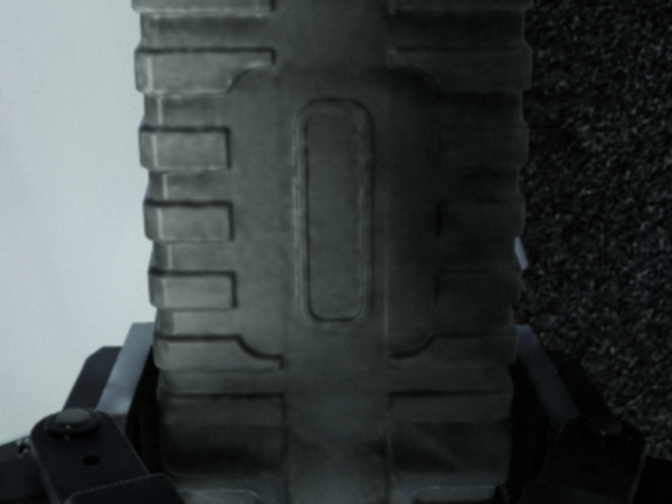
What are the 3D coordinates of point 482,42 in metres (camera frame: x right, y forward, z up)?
(0.019, 0.142, 0.027)

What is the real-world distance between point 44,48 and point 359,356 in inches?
5.20

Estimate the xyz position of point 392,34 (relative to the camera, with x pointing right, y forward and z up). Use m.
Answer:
(0.007, 0.141, 0.029)

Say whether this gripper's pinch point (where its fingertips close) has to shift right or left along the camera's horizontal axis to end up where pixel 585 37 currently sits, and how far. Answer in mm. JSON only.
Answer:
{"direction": "right", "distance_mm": 219}

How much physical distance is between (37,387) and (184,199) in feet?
0.465

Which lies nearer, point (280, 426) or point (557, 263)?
point (280, 426)

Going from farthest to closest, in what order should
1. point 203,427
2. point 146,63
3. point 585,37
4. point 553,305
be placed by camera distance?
1. point 553,305
2. point 585,37
3. point 203,427
4. point 146,63

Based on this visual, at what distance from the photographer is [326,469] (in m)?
0.169

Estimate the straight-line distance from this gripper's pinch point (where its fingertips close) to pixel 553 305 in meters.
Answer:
0.844

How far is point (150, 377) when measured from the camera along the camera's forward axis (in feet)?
0.549

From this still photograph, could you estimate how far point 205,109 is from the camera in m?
0.142

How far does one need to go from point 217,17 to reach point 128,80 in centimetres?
11.5

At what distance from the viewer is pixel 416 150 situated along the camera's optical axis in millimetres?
145

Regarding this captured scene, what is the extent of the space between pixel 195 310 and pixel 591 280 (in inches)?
35.28

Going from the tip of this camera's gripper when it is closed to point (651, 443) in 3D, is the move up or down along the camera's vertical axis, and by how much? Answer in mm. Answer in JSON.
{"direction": "down", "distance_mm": 165}

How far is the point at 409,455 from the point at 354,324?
24 mm

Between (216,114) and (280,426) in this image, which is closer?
(216,114)

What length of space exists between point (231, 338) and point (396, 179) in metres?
0.033

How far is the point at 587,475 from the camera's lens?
0.140 meters

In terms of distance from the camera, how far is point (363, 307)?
15.2 centimetres

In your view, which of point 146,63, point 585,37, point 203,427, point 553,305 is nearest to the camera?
point 146,63

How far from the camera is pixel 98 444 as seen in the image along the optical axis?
144 mm

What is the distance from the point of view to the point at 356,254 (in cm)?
15.0

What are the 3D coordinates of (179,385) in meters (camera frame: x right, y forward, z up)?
(-0.023, 0.158, -0.020)

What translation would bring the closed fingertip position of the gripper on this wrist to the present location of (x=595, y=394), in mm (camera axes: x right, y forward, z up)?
(42, -26, -2)

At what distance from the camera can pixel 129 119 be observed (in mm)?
252
